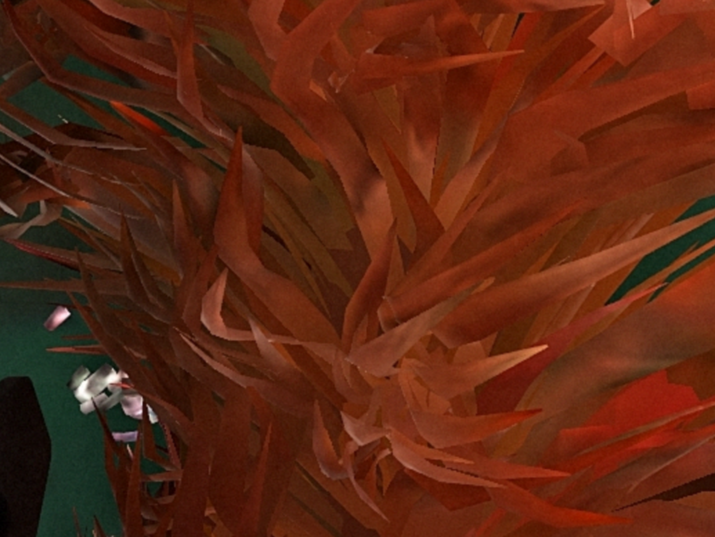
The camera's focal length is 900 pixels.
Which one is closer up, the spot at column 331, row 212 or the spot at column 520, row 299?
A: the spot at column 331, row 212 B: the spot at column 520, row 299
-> B: the spot at column 520, row 299
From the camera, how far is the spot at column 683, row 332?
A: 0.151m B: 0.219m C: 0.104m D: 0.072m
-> C: 0.104m
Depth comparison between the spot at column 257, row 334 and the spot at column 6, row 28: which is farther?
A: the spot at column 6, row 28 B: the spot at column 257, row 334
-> A: the spot at column 6, row 28
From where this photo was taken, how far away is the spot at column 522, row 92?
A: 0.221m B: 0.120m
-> B: 0.120m
